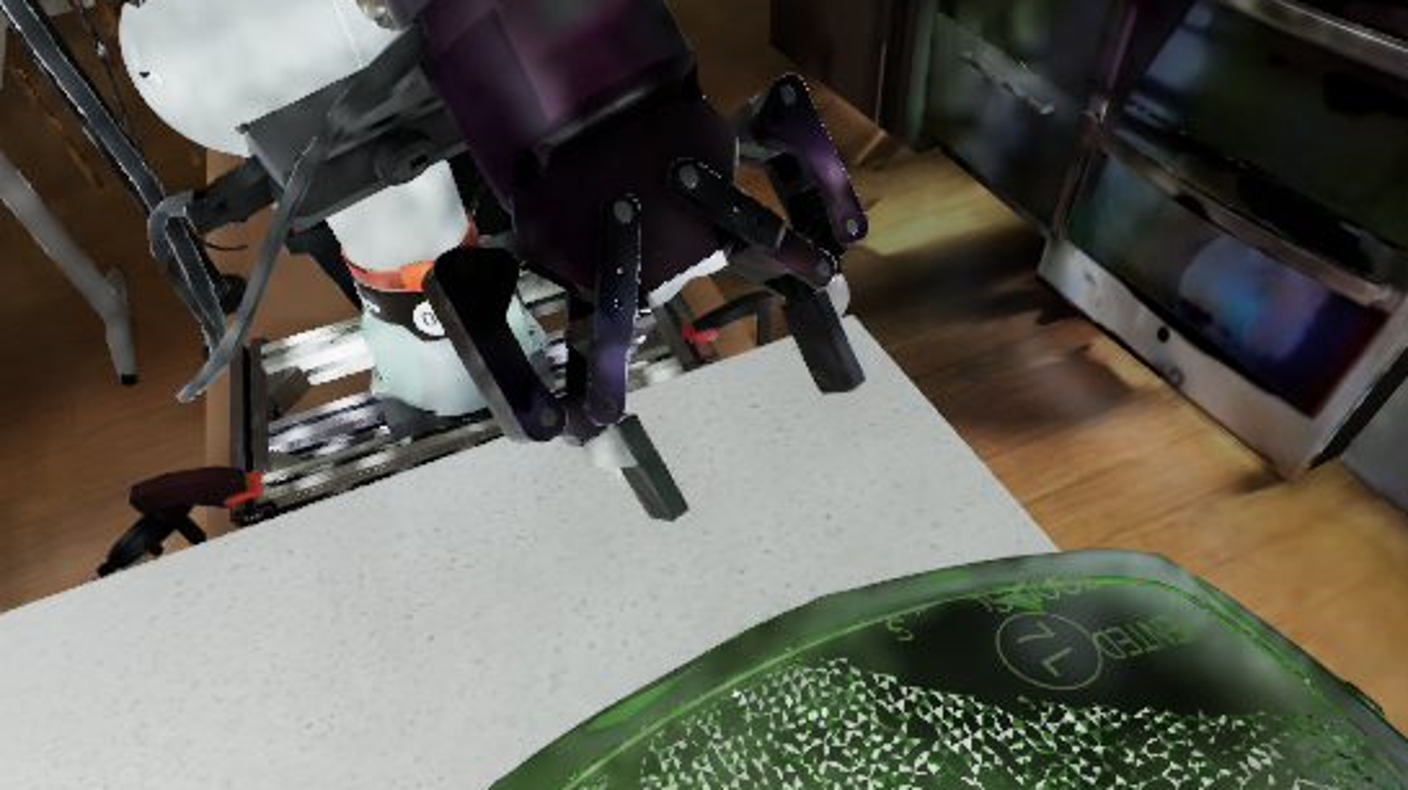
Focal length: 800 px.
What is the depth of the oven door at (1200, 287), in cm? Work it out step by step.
Physical span: about 72.5 cm
Edges: (1054, 212), (1379, 379)
Apparent span = sqrt((1379 - 1054)^2 + (379 - 212)^2) = 365 px
Distance = focal length * physical span / apparent span = 800 * 72.5 / 365 = 158.9 cm
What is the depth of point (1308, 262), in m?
1.277
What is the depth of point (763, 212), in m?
0.256
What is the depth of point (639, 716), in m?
0.214
